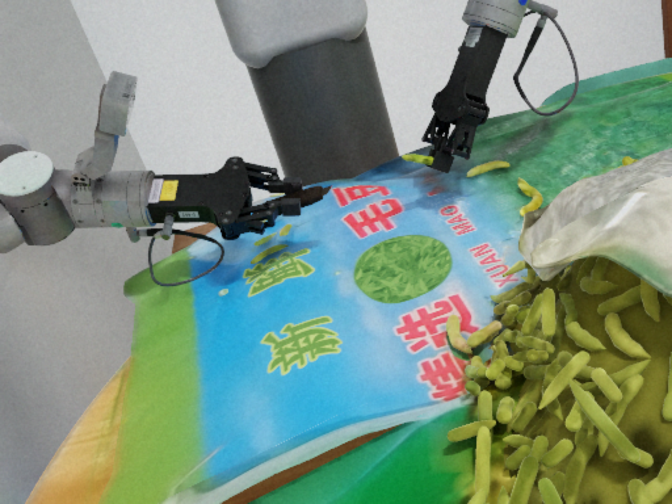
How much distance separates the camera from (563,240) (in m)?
0.546

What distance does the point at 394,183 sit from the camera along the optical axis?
0.908 meters

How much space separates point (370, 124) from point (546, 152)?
0.261 meters

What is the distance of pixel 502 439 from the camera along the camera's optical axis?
526mm

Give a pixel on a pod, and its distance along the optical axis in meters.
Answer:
[530, 193], 0.797 meters

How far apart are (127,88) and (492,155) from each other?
43.1 cm

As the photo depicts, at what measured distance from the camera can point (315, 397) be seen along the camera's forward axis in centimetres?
61.5

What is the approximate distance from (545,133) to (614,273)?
1.389 feet

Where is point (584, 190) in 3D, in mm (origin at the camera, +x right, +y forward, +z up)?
(189, 587, 46)

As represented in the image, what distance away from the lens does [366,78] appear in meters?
1.020

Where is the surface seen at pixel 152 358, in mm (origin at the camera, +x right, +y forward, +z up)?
(-175, 739, -102)

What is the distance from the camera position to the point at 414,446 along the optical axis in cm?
53.9

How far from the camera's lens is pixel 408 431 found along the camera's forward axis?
55.1 centimetres

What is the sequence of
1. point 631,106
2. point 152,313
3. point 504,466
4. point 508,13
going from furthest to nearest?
point 631,106 > point 152,313 > point 508,13 > point 504,466

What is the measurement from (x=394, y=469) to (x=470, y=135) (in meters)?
0.355

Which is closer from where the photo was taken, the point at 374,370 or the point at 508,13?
the point at 374,370

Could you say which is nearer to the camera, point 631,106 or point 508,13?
point 508,13

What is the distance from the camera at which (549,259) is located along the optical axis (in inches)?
21.22
